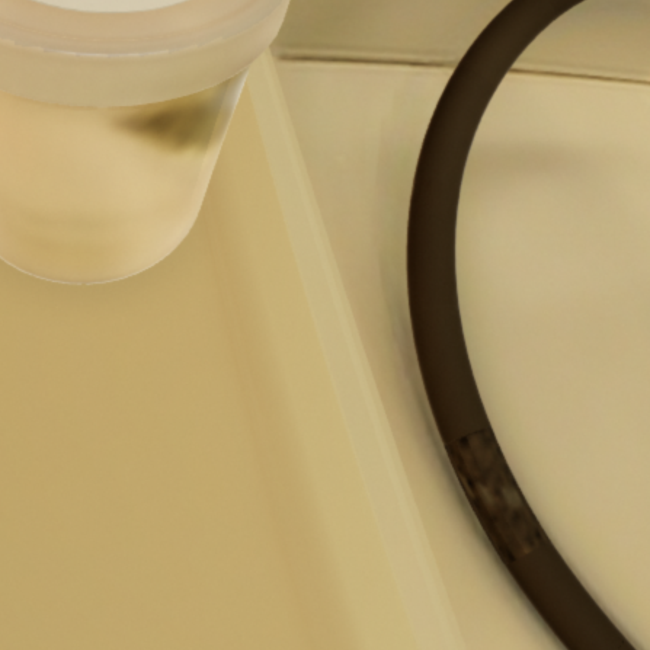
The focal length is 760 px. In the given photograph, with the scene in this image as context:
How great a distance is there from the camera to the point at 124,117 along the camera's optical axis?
0.474 ft

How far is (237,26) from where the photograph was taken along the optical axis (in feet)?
0.45

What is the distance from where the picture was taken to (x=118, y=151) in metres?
0.15

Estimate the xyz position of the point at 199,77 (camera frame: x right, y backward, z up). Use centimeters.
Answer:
(-2.5, -14.1, 4.7)

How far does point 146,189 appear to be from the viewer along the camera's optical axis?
17.2 cm

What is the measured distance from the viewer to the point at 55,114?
5.50 inches

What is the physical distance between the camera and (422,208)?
210mm

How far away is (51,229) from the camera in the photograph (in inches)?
6.94

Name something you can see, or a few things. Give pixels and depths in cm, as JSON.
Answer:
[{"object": "black hose", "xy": [439, 309], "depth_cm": 20.5}]

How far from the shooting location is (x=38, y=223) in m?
0.17

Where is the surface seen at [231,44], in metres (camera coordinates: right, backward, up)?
(-0.019, -0.139, 0.054)

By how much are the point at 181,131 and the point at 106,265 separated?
0.05m

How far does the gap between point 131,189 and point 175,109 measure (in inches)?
1.04
